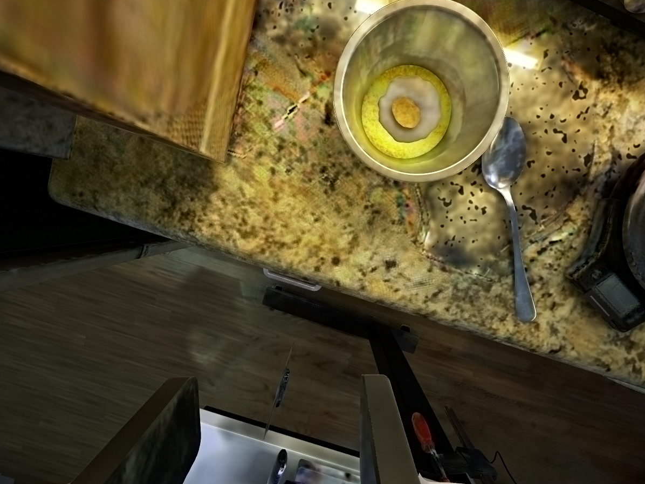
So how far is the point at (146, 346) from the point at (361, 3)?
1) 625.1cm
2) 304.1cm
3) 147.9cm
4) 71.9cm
3
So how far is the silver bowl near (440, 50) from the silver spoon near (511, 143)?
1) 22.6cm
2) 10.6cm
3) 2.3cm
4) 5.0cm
2
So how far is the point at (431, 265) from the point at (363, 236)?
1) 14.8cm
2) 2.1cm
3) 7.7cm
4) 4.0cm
3
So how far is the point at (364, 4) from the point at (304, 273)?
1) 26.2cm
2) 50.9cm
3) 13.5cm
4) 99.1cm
1
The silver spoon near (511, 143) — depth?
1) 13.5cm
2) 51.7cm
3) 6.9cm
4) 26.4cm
4
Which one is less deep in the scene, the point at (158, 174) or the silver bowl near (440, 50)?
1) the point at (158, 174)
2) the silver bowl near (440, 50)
2
